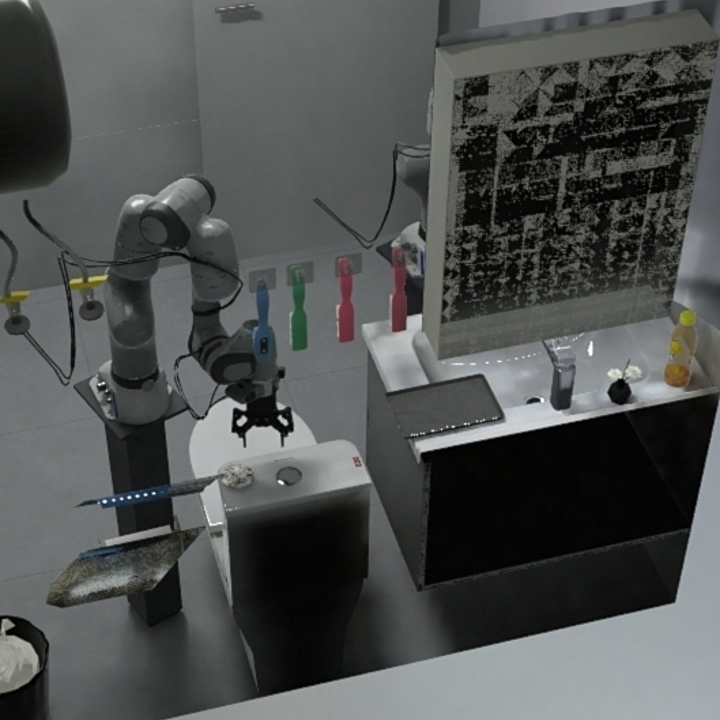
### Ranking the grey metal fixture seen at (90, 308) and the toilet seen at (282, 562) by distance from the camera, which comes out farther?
Of the grey metal fixture seen at (90, 308) and the toilet seen at (282, 562), the more remote from the camera is the toilet.

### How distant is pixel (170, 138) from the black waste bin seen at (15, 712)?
The 3D distance between the black waste bin seen at (15, 712) and pixel (170, 138) comes to 206 cm.

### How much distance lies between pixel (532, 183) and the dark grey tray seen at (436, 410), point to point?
The estimated distance from the dark grey tray seen at (436, 410) to pixel (532, 183) is 71 cm.

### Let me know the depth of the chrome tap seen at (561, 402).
The depth of the chrome tap seen at (561, 402) is 427 cm.

